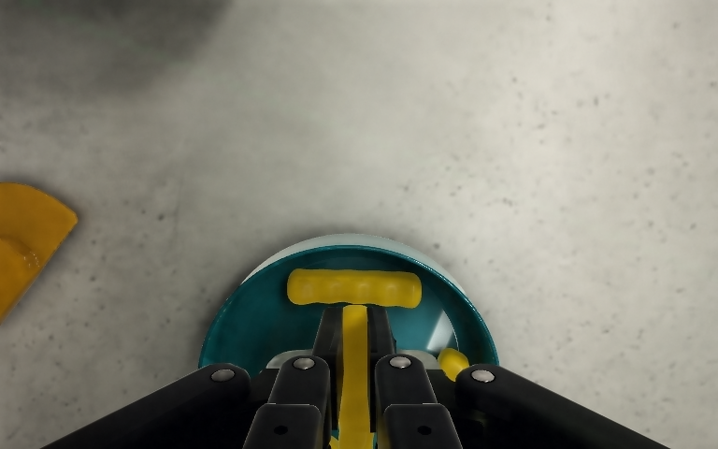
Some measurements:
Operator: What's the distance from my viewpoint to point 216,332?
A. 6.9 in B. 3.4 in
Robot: A.
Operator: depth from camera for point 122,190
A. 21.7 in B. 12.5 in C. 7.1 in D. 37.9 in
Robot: C.
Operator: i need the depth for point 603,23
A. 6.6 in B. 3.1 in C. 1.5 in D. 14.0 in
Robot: A.
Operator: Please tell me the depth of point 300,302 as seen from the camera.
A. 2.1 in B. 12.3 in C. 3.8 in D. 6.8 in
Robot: D.
